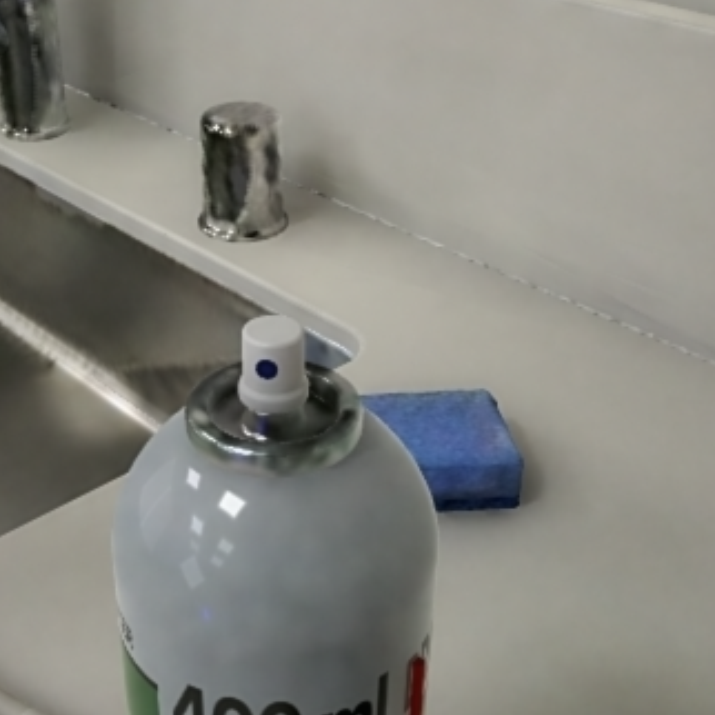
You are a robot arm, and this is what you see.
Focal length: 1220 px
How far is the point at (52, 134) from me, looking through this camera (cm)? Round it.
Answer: 80 centimeters.
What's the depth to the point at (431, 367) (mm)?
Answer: 567 millimeters.
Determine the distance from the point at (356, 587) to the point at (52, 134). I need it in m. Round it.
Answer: 0.65 meters.
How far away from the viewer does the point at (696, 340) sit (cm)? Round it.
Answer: 58 centimeters.
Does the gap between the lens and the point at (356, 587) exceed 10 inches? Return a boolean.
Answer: False
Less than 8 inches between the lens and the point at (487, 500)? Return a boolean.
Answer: False
